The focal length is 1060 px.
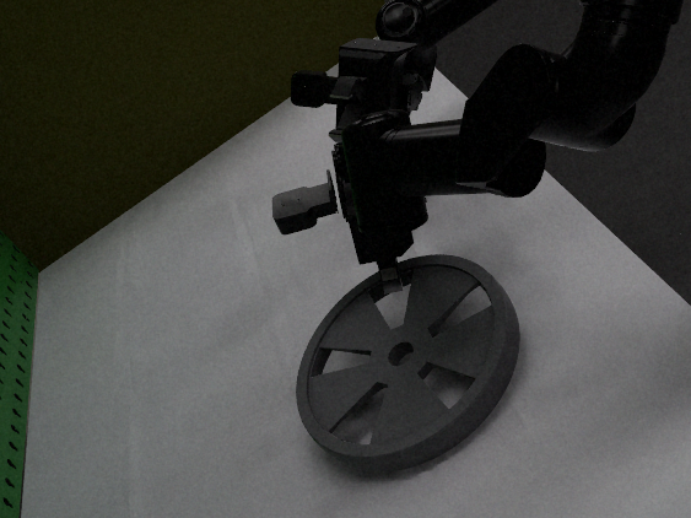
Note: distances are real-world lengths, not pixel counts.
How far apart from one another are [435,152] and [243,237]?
2.940ft

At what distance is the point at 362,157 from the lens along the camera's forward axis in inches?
43.63

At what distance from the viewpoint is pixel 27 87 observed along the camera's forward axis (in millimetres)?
2145

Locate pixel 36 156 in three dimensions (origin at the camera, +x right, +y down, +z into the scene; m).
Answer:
(-0.644, -0.214, 2.210)

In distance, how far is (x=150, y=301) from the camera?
74.54 inches

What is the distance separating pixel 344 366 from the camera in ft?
4.627

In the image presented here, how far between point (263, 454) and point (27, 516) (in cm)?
44.3

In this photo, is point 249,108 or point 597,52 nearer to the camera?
point 597,52

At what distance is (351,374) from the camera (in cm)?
128.7

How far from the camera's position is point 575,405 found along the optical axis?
112.0 cm

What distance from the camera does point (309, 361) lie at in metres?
1.332

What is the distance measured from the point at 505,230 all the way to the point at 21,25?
1.155 m

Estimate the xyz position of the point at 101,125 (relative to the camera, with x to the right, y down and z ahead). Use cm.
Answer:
(-51.0, -27.8, 221.1)

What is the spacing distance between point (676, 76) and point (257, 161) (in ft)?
4.457

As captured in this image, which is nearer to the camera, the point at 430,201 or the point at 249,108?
the point at 430,201

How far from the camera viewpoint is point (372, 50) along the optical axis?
4.645 feet
